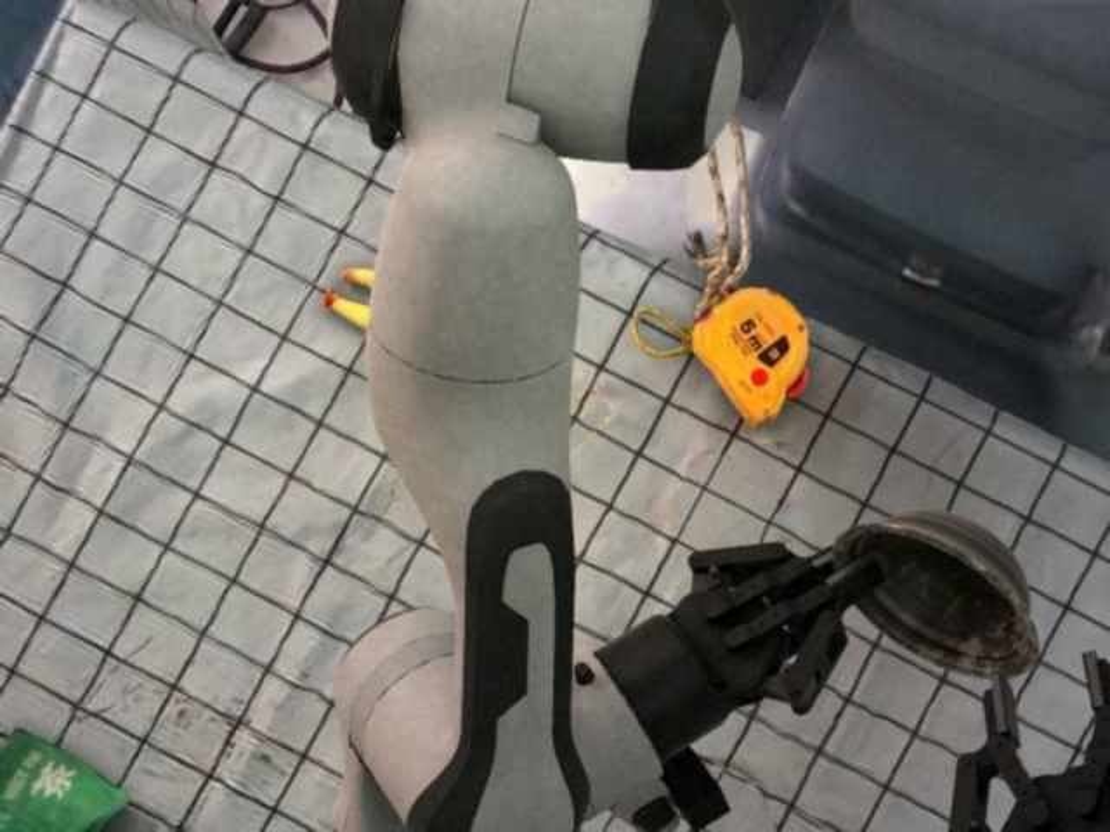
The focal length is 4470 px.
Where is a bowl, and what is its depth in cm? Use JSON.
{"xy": [972, 623], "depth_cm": 261.0}
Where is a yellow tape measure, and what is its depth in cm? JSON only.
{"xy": [746, 359], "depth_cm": 280.8}
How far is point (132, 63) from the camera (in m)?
2.90
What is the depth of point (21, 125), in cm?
290.3
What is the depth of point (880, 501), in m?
2.82
